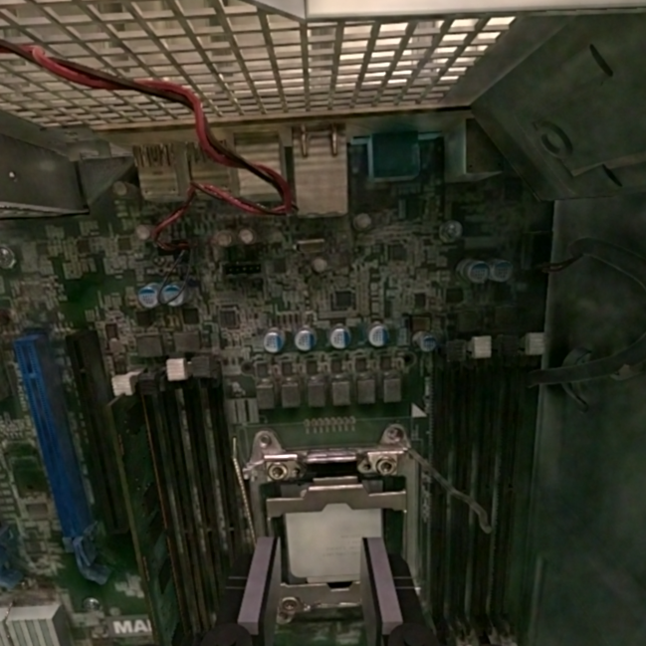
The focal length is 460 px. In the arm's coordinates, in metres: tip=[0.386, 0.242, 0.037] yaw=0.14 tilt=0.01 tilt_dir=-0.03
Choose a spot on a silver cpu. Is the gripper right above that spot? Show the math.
Silver cpu: at (313, 556)
Where the gripper would land: (318, 495)
Offset right in the picture ≈ -0.003 m
Offset up in the picture ≈ -0.034 m
Picture right, in the arm's axes = (cos(yaw), sin(yaw)) = (cos(0.14), sin(0.14)) = (0.990, 0.140)
Picture up, in the arm's axes = (-sin(yaw), cos(yaw)) = (-0.140, 0.990)
Move = offset right × picture right + offset up × picture up = -0.003 × (0.990, 0.140) + (-0.034) × (-0.140, 0.990) = (0.002, -0.034) m
Goal = tip + move = (0.386, 0.242) + (0.002, -0.034) = (0.388, 0.208) m
Length of the move = √(0.002² + (-0.034)²) = 0.034 m
Lined up (within 0.02 m)? 0.034 ≥ 0.02, so no
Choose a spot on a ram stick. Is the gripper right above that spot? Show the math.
Ram stick: at (155, 580)
Where the gripper would land: (318, 495)
Offset right in the picture ≈ -0.068 m
Offset up in the picture ≈ -0.032 m
Picture right, in the arm's axes = (cos(yaw), sin(yaw)) = (cos(0.14), sin(0.14)) = (0.990, 0.140)
Picture up, in the arm's axes = (-sin(yaw), cos(yaw)) = (-0.140, 0.990)
Move = offset right × picture right + offset up × picture up = -0.068 × (0.990, 0.140) + (-0.032) × (-0.140, 0.990) = (-0.063, -0.041) m
Goal = tip + move = (0.386, 0.242) + (-0.063, -0.041) = (0.323, 0.201) m
Length of the move = √((-0.063)² + (-0.041)²) = 0.075 m
Lined up (within 0.02 m)? 0.075 ≥ 0.02, so no
